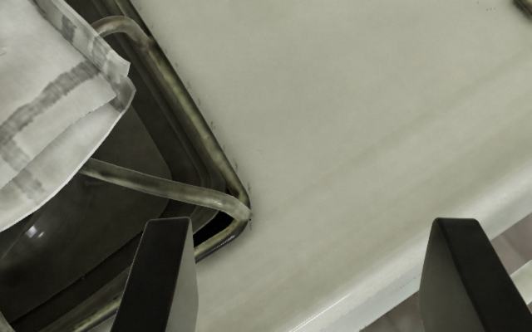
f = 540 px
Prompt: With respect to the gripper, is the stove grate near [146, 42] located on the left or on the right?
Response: left

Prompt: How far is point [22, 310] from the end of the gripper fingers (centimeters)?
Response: 21.2

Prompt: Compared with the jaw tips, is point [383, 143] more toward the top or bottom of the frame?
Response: Top

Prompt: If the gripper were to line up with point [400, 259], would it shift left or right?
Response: right

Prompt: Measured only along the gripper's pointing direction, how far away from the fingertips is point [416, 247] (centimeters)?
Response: 10.9

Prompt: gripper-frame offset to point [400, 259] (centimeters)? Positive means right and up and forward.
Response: (5.1, -9.3, 10.5)

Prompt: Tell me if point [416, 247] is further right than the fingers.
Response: Yes

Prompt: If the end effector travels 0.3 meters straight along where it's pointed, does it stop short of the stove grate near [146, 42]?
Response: No

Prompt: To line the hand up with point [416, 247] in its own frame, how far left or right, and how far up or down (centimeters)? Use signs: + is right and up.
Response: (5.9, -8.9)

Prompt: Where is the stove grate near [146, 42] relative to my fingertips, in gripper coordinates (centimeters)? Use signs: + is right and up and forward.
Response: (-6.6, -2.2, 18.4)

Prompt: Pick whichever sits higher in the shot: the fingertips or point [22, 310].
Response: The fingertips

